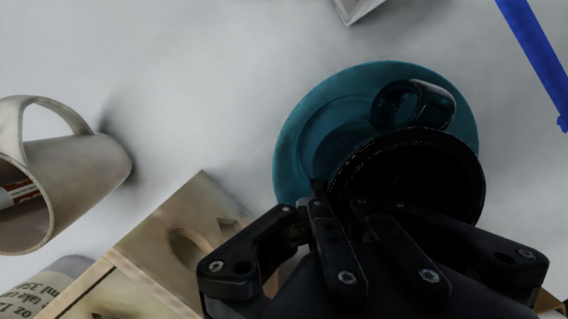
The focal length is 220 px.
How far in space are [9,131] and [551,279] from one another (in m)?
0.62

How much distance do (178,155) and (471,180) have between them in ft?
0.88

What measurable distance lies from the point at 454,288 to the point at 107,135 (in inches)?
12.22

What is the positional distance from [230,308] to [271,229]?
0.04 m

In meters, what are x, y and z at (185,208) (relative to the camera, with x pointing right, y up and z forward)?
(-0.087, -0.043, 0.191)

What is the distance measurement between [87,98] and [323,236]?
292 mm

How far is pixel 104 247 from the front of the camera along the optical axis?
0.29 metres

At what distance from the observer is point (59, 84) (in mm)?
234

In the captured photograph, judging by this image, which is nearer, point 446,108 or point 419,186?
point 446,108

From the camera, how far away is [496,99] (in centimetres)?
24.2

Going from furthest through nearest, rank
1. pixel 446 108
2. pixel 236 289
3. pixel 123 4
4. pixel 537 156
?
pixel 537 156 > pixel 123 4 > pixel 446 108 > pixel 236 289

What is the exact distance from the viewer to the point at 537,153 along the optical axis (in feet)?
0.85

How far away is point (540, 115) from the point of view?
0.25m

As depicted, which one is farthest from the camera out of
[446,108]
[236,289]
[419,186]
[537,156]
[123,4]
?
[537,156]

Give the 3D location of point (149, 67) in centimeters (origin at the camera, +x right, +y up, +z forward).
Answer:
(-14.2, 9.7, 23.0)

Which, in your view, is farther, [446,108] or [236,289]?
[446,108]

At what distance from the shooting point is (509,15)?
22.0cm

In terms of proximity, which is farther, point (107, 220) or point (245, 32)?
point (107, 220)

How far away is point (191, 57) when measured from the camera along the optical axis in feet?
0.75

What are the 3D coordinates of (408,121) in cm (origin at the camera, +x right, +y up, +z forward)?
(8.1, 2.4, 14.0)

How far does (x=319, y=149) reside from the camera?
201mm

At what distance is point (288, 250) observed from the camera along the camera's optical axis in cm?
12.0

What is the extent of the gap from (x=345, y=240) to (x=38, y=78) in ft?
1.12
